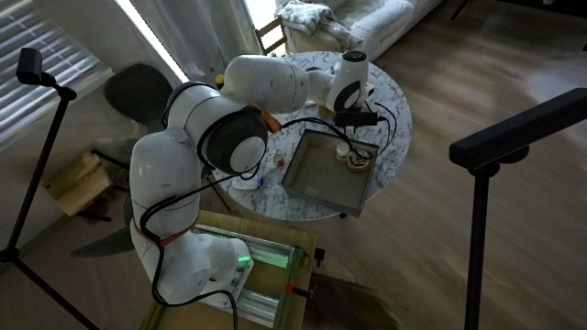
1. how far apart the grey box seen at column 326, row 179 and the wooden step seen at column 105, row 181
About 6.1 ft.
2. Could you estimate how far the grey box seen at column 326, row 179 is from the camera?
Roughly 2.8 ft from the viewpoint.
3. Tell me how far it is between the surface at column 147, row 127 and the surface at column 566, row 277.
Approximately 9.7 ft.
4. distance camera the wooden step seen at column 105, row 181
5.4 ft.
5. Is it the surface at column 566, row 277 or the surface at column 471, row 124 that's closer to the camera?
I'd say the surface at column 566, row 277.
